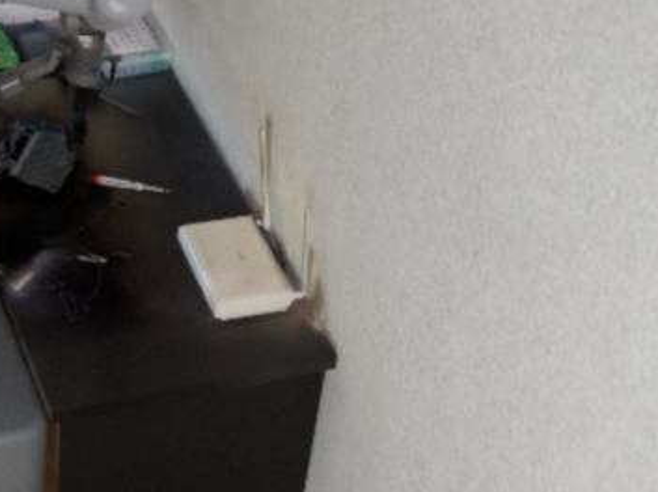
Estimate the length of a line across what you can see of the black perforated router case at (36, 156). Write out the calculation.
Physical size ≈ 12.4 cm
Endpoints: (2, 141), (68, 171)
Size in pixels = sqrt((68 - 2)^2 + (171 - 141)^2) = 72 px
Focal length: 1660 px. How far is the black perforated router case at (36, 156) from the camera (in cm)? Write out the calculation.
Depth = focal length * physical size / size in pixels = 1660 * 12.4 / 72 = 285.9 cm
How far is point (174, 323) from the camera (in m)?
2.574
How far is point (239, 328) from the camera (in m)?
2.575
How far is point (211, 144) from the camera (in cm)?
291.9
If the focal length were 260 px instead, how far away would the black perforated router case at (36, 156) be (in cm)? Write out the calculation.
Depth = focal length * physical size / size in pixels = 260 * 12.4 / 72 = 44.8 cm
